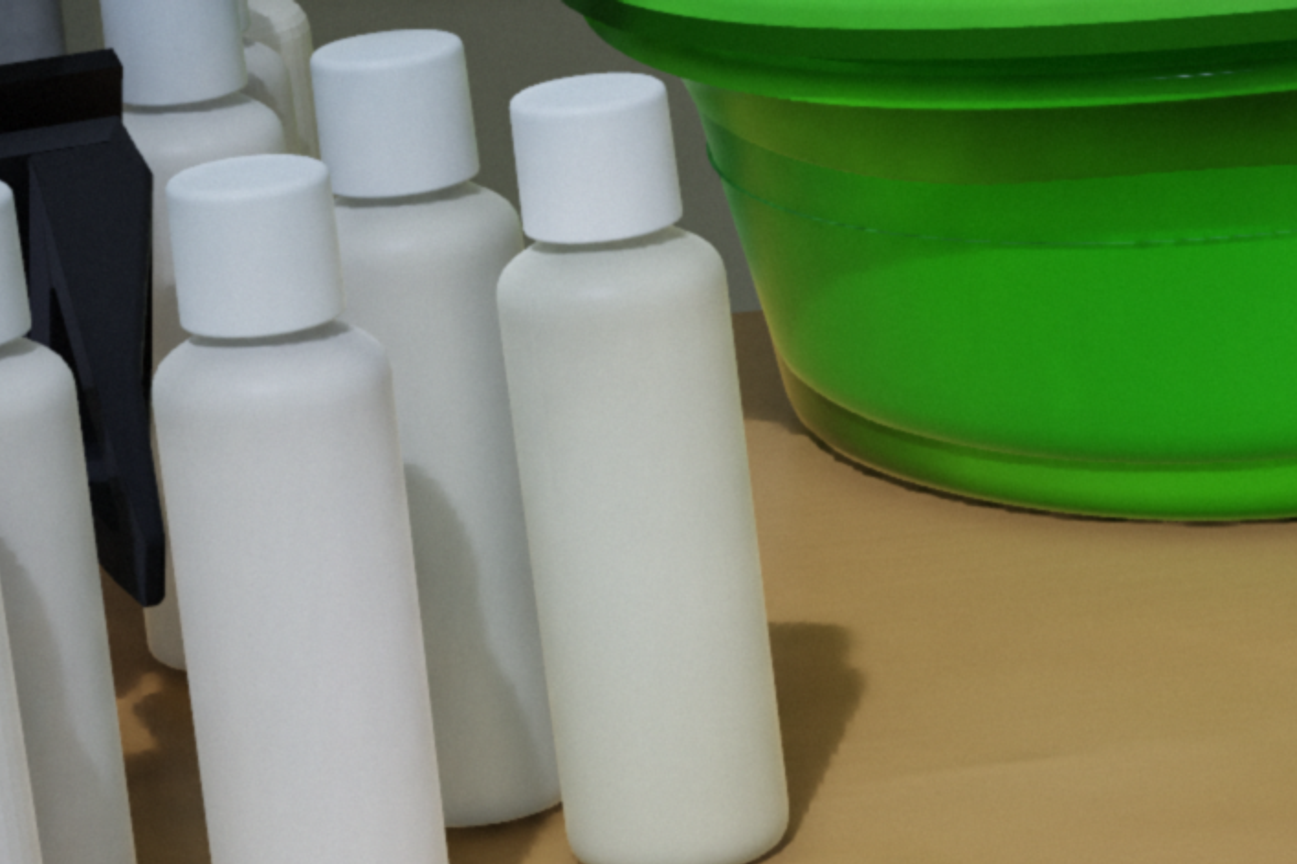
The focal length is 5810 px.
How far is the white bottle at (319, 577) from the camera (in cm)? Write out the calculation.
Actual size ≈ 3.7 cm
Endpoints: (178, 596), (414, 566)
Size in the image = sqrt((414 - 178)^2 + (596 - 566)^2) = 238 px
Distance = focal length * actual size / size in the image = 5810 * 3.7 / 238 = 90.3 cm
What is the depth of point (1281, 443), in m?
1.106
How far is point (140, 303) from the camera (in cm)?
96.3
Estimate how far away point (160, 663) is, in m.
1.094
